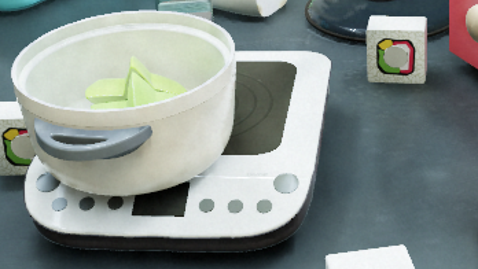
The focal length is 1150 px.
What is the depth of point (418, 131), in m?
0.688
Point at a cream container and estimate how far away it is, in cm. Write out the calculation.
Location: (132, 142)
Edge pixels: (22, 115), (234, 91)
Size in pixels = sqrt((234 - 22)^2 + (115 - 91)^2) = 213 px
Actual size: about 10.7 cm
Distance = focal length * actual size / size in pixels = 1150 * 10.7 / 213 = 57.8 cm
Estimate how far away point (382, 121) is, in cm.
70.2
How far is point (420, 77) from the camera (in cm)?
74.0
